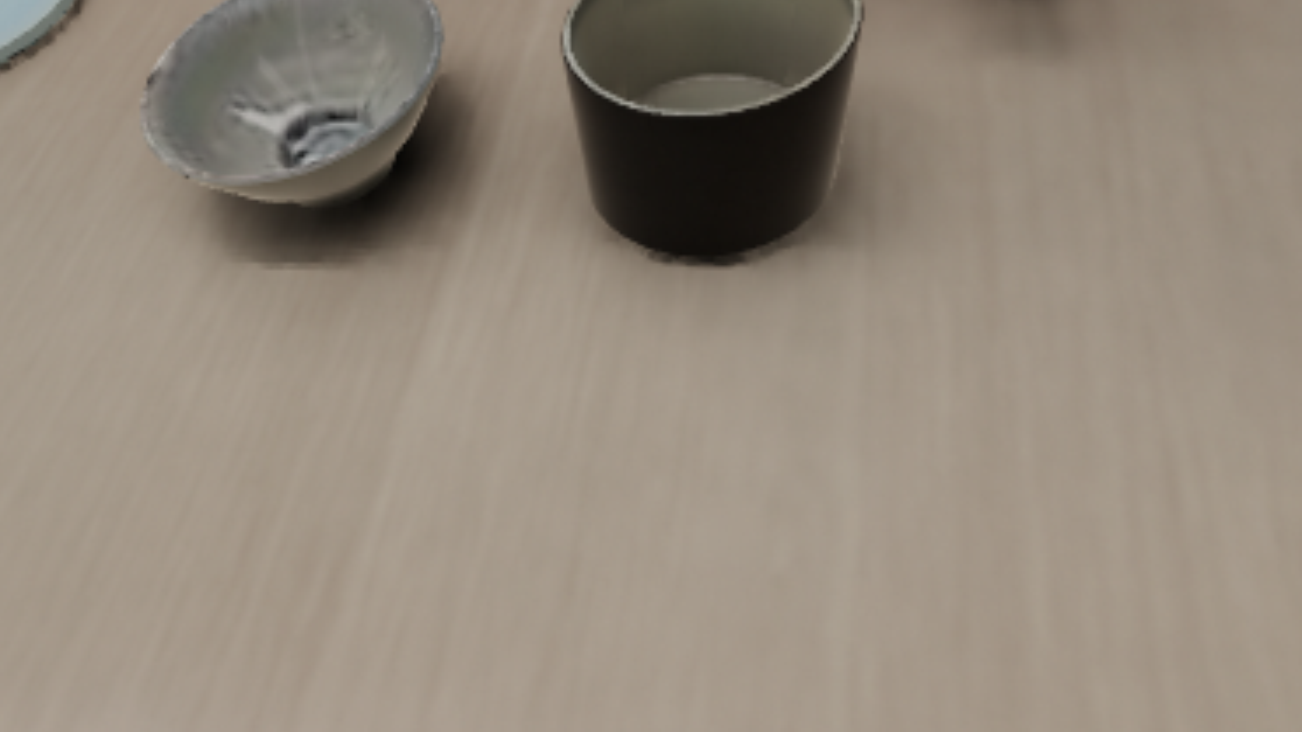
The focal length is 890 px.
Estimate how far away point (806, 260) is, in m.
0.19
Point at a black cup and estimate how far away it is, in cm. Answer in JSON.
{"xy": [694, 43], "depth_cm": 21.2}
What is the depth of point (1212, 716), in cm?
13.7
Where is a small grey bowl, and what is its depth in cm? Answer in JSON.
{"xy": [337, 103], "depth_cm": 23.5}
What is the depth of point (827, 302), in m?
0.19
